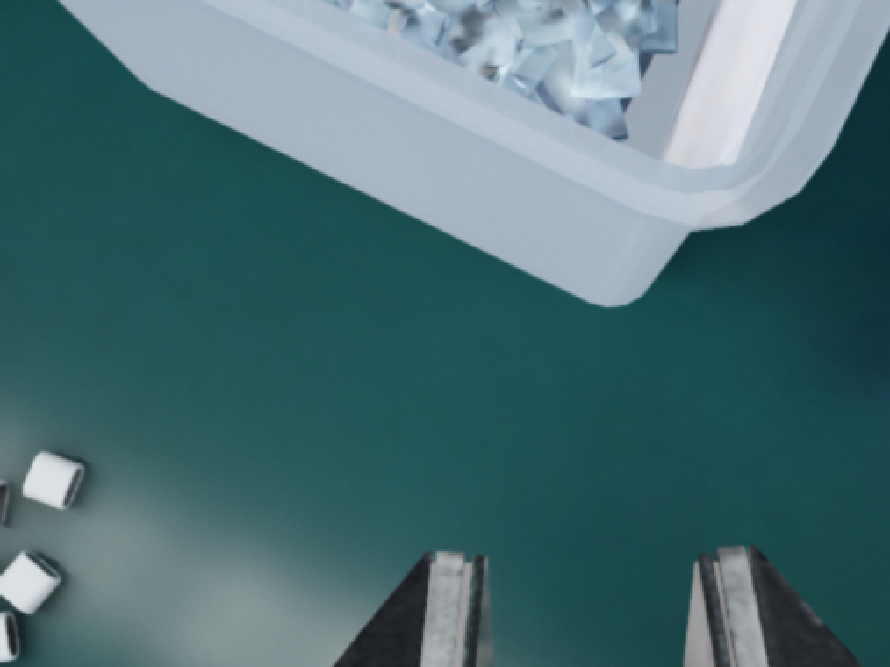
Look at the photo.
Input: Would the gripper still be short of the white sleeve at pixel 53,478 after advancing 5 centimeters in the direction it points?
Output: Yes
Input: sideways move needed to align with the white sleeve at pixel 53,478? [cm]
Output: Left 11.6 centimeters
